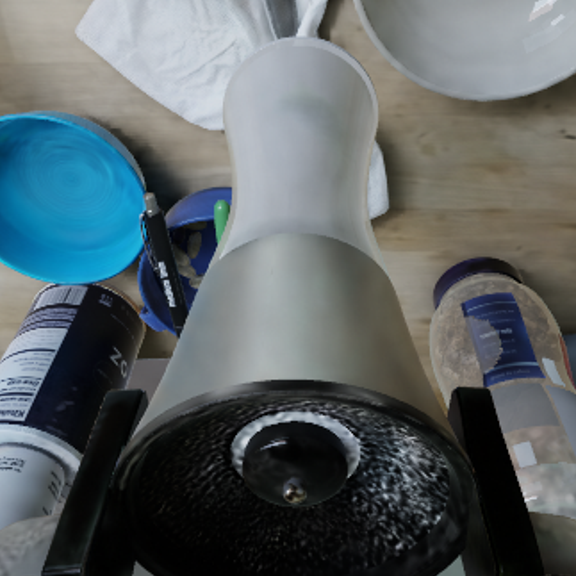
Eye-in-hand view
Between the point at x=75, y=163 and the white cloth at x=173, y=4, the distance is 12 cm.
The z-distance from the camera to the white cloth at x=173, y=4 is 35 cm.
Relative to the camera, the point at x=163, y=453 sits at a depth of 11 cm.
As far as I can tell, the point at x=131, y=29 is 36 cm from the camera.
The photo places the point at x=254, y=378 at a depth of 10 cm.
Seen from the camera, the point at x=494, y=152 lies at a depth of 39 cm.
The depth at the point at x=75, y=163 is 41 cm.
